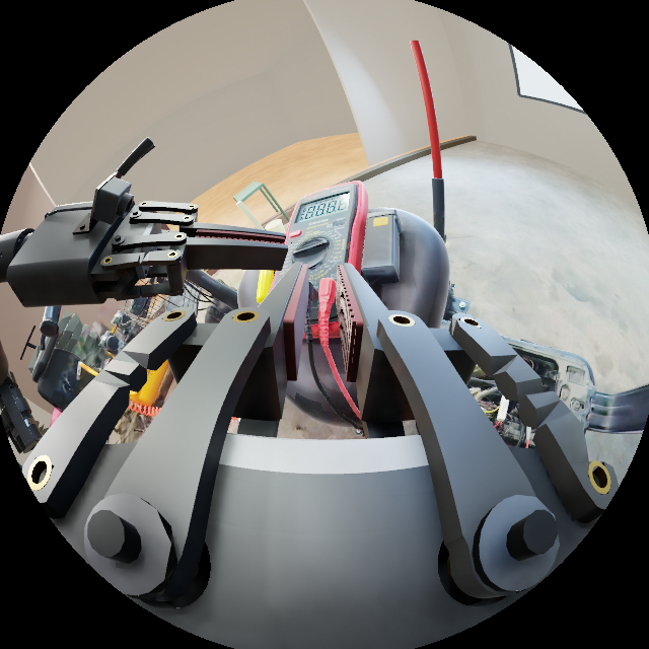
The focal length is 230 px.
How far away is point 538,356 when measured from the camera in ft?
0.866

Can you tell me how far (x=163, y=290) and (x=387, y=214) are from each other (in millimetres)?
194

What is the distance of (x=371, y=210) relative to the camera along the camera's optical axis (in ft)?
0.806

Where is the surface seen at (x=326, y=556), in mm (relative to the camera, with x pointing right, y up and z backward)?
(0, -22, -14)

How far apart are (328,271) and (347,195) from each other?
10.9cm

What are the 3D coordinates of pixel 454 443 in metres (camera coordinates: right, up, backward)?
(0.015, -0.014, -0.021)

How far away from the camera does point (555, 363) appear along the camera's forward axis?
0.247 m

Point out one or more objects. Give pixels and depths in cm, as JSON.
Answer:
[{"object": "small dark grey box", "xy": [385, 260], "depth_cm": 17.2}, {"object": "red lead plug", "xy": [325, 304], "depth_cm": 16.1}]

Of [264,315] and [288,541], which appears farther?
[264,315]

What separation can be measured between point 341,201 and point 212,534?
0.265 m

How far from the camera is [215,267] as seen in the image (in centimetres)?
15.5

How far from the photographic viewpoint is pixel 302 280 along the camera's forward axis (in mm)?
94

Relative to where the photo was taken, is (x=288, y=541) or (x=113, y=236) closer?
(x=288, y=541)

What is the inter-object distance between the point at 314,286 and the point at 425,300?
9.1 cm

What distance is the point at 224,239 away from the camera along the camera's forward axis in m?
0.146

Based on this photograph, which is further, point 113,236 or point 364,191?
point 364,191

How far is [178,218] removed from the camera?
5.35 inches

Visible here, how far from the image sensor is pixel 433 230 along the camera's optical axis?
205 millimetres
